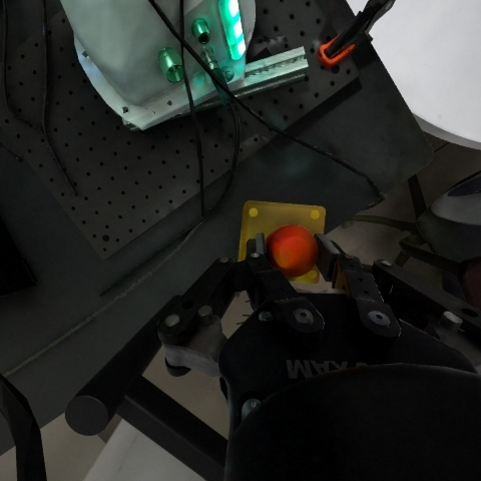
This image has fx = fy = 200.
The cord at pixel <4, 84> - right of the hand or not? Nope.
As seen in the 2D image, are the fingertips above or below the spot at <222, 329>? Above.
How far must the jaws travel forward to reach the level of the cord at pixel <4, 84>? 182 mm.
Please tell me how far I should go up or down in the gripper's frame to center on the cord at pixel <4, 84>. Up: 149 mm.
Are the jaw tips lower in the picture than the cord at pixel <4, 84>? Yep.
